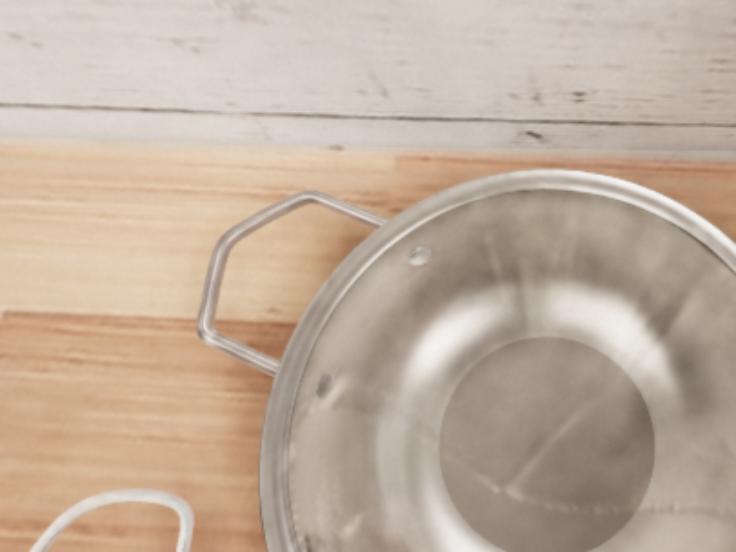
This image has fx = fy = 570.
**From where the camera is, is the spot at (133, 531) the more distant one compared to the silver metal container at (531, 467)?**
Yes

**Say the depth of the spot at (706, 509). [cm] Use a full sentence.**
Measured from the camera, the spot at (706, 509) is 9.7 cm away.

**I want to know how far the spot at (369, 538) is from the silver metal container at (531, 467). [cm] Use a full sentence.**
Measured in 3D, the distance from the spot at (369, 538) to the silver metal container at (531, 467) is 3.5 cm.

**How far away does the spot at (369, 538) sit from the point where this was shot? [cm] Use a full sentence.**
In camera coordinates, the spot at (369, 538) has a depth of 11.2 cm.

